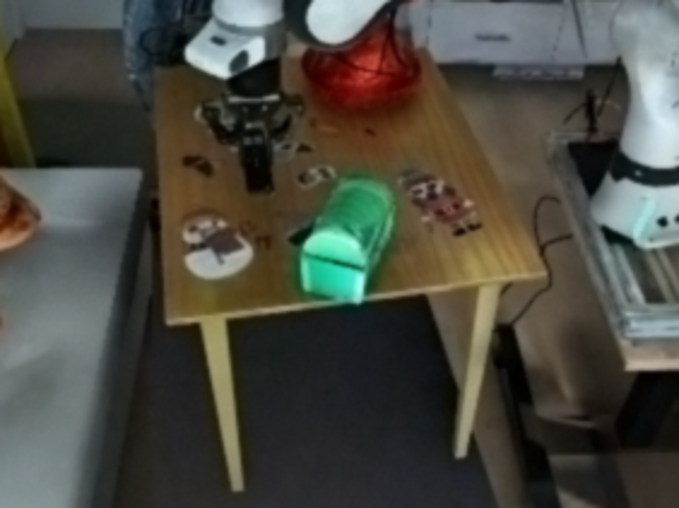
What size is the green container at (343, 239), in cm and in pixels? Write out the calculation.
Physical size ≈ 16.0 cm
Edges: (323, 293), (373, 178)
Size in pixels = sqrt((373 - 323)^2 + (293 - 178)^2) = 125 px
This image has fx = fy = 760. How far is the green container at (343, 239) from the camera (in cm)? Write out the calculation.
Distance = focal length * physical size / size in pixels = 760 * 16.0 / 125 = 97.3 cm
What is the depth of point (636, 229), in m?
1.294
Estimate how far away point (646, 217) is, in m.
1.275
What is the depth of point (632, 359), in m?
1.179
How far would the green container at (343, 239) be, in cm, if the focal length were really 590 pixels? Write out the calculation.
Distance = focal length * physical size / size in pixels = 590 * 16.0 / 125 = 75.5 cm
